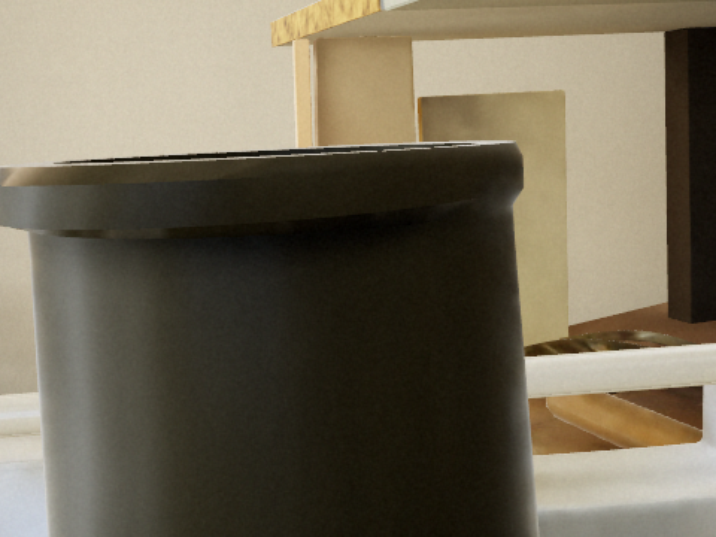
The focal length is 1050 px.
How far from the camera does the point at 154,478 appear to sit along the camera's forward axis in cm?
7.8

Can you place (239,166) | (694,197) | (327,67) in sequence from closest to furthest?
1. (239,166)
2. (327,67)
3. (694,197)

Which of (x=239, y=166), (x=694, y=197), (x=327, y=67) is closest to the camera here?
(x=239, y=166)

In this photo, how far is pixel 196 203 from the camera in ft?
0.215

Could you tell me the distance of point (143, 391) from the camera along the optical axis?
0.077 m

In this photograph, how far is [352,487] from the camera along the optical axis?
7.7cm

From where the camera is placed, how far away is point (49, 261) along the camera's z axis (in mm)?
82

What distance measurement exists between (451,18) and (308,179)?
1021 mm

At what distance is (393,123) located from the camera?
47.55 inches

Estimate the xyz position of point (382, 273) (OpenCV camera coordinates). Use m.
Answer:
(0.002, 0.000, 0.076)

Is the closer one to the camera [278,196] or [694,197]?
[278,196]

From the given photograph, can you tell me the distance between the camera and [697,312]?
144.7 cm

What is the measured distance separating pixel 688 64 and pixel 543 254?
32.8cm

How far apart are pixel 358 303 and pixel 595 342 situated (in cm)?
113.9

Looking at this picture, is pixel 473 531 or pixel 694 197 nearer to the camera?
pixel 473 531

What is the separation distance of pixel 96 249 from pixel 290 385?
0.058 ft

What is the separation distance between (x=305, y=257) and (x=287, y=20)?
1181 mm

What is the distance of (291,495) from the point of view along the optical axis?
2.99 inches

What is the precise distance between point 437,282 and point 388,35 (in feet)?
3.862

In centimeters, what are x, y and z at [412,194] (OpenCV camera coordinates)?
(0.4, -0.5, 7.3)

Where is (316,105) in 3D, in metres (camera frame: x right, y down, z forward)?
(-0.047, -0.185, 1.194)

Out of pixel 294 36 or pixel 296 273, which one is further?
pixel 294 36

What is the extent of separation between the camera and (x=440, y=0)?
2.840 ft
